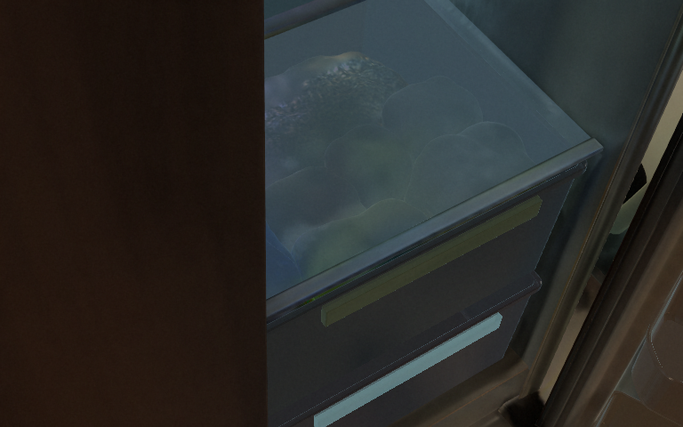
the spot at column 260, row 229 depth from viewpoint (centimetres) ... 59.8
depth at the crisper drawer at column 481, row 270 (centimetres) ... 114.0
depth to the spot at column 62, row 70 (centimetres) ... 42.3
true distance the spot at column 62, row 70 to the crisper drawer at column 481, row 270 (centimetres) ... 78.1
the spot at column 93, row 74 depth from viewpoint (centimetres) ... 43.4
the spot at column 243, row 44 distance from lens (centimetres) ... 47.4
